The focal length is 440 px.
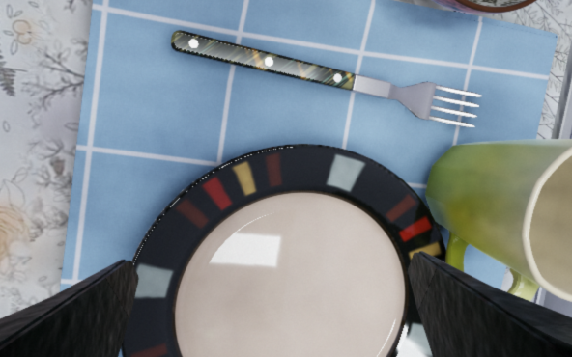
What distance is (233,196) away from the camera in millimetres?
268

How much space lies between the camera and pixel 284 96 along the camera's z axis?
0.28 meters

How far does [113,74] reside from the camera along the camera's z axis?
25.5 centimetres

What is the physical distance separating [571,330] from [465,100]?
261mm

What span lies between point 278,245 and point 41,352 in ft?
0.67

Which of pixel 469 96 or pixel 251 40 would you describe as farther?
pixel 469 96

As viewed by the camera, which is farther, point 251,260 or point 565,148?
point 251,260

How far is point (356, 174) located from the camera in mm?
283

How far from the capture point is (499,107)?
0.32m

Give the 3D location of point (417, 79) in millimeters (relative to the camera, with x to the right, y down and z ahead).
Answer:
(91, -69, 302)

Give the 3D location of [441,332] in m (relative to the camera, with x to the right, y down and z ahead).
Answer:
(0.043, 0.043, 0.121)

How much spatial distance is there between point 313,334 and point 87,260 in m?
0.16

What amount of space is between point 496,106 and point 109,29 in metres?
0.27

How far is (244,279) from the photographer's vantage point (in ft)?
0.94

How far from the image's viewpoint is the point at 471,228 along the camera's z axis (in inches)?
10.18

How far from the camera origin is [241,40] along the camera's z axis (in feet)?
0.89

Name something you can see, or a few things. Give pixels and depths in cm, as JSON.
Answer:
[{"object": "dark handled utensil", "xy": [224, 53], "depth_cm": 26.0}]
